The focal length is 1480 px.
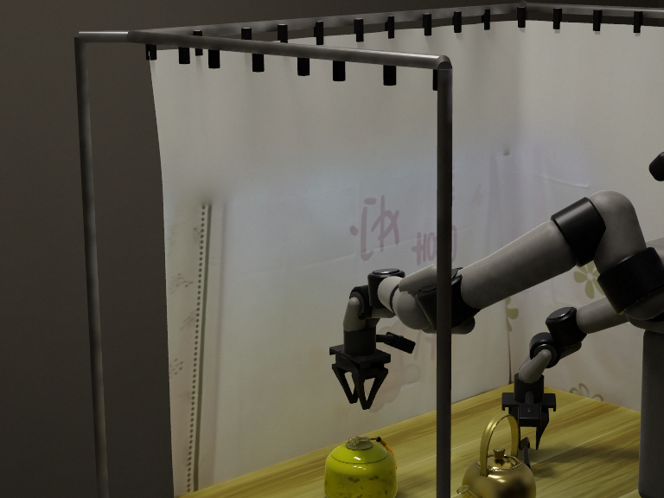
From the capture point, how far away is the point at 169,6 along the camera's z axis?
146.85 inches

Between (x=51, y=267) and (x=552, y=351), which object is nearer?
(x=552, y=351)

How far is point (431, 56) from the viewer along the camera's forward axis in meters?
1.972

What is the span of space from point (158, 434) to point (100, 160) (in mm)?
764

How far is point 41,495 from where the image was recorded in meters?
3.698

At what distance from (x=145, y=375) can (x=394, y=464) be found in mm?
1374

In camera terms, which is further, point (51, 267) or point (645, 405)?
point (51, 267)

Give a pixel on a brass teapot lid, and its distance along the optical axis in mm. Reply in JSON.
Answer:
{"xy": [493, 463], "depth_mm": 2541}

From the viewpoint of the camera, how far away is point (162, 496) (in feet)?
12.995

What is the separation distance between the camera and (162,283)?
3.849 m

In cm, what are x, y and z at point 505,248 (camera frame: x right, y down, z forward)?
(25.6, -0.1, 217.7)

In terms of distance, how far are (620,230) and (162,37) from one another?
804 millimetres

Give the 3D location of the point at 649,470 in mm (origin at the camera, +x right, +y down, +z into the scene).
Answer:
(490, 342, 2269)

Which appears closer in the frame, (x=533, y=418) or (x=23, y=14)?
(x=533, y=418)

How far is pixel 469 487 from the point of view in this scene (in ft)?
8.314

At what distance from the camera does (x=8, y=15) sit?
343.0 cm

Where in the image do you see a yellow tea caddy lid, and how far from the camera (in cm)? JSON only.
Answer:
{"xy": [352, 455], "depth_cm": 259.8}

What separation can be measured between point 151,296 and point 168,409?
32.0 cm

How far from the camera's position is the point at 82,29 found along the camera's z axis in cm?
357.0
